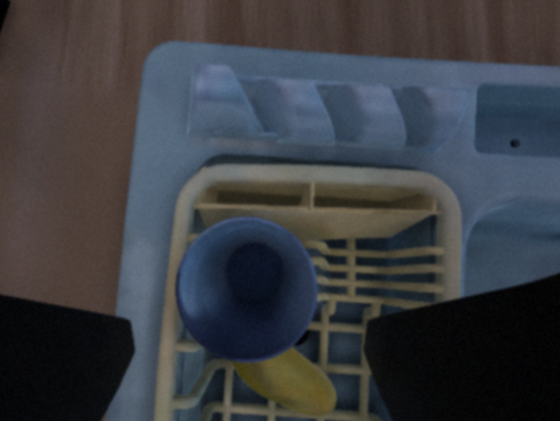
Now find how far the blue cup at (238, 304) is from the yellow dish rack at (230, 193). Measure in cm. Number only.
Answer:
6.2
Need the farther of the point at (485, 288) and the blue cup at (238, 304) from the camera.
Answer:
point at (485, 288)
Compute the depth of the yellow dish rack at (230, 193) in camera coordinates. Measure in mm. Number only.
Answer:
194
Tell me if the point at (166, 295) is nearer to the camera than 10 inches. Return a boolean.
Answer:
True
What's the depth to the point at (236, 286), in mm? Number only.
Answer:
184
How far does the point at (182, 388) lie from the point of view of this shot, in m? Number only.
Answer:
0.159
